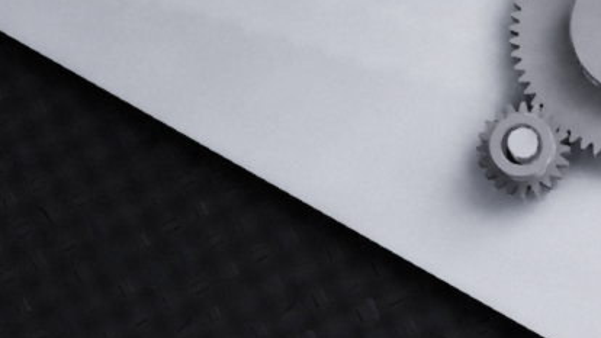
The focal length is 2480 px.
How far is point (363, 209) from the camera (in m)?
0.609
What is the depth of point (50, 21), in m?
0.617
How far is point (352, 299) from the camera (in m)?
0.615
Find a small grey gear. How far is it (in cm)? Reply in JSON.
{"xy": [514, 179], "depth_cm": 59.2}
